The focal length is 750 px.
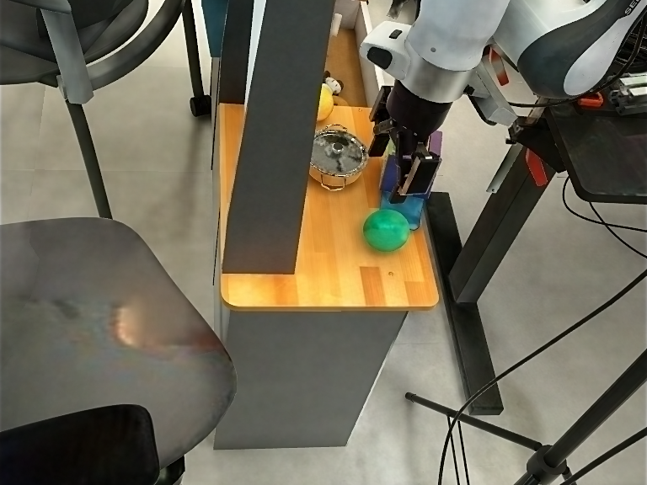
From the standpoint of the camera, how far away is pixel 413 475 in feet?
4.87

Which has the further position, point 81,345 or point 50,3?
point 50,3

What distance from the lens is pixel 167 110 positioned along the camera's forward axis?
2003 millimetres

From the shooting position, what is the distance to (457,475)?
4.507ft

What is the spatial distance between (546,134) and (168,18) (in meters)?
0.81

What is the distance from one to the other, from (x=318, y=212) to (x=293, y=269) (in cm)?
12.3

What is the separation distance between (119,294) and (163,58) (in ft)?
4.00

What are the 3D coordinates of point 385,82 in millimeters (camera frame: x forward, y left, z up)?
(2227, -183, 474)

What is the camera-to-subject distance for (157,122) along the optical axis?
1970mm

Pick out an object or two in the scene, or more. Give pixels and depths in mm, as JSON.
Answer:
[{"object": "chair", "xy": [40, 54], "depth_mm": 1409}, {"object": "green ball", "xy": [390, 228], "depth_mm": 1027}, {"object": "small steel pan", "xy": [343, 180], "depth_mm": 1124}, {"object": "light stand", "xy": [546, 457], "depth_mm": 1083}]

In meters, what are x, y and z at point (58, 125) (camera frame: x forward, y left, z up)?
(1.905, 0.669, 0.295)

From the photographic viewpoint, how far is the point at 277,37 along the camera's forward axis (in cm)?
71.4

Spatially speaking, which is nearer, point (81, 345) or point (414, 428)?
point (81, 345)

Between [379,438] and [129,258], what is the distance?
2.234 feet

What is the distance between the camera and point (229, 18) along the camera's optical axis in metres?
1.09

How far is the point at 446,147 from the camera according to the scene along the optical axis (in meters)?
2.09

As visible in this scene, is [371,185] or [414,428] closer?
[371,185]

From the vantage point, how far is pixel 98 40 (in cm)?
146.9
